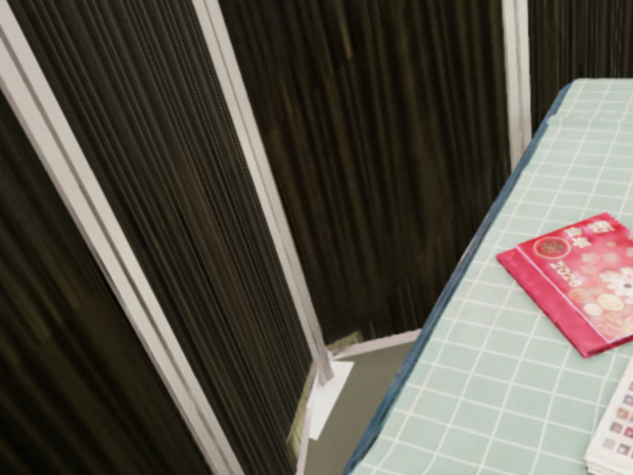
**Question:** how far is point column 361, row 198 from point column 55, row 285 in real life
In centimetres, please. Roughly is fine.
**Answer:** Approximately 85 centimeters

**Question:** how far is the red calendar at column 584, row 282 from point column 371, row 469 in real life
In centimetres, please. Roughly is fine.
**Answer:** Approximately 36 centimeters

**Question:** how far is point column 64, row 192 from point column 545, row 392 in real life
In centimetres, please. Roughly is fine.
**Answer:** Approximately 59 centimeters

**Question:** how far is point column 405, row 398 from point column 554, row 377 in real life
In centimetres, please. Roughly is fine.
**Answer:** Approximately 17 centimeters

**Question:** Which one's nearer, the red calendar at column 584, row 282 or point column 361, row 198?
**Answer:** The red calendar at column 584, row 282

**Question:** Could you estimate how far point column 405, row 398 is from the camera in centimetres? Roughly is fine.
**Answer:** Approximately 76 centimeters

